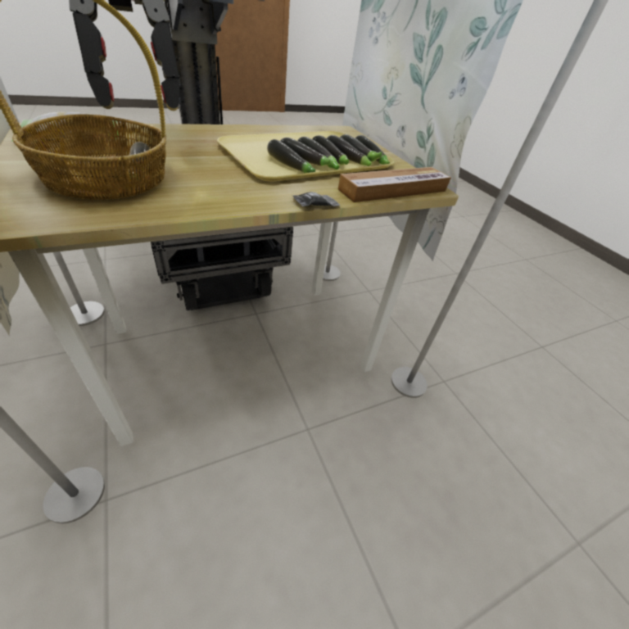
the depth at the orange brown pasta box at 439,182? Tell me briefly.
0.835 m or so.
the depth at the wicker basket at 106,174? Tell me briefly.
0.590 m or so.
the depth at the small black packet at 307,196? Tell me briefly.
0.705 m or so.
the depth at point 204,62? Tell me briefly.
1.182 m or so.
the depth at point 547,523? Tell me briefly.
1.005 m or so.
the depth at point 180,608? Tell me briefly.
0.777 m or so.
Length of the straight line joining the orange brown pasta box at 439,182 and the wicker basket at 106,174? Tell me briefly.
Around 0.721 m.
